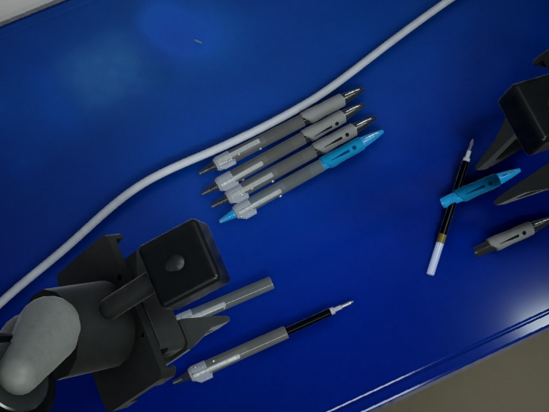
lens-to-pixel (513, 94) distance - 25in
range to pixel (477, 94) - 32in
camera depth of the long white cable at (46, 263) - 31in
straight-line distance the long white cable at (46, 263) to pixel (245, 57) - 9in
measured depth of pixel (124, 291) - 25in
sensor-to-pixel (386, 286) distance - 31in
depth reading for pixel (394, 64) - 33in
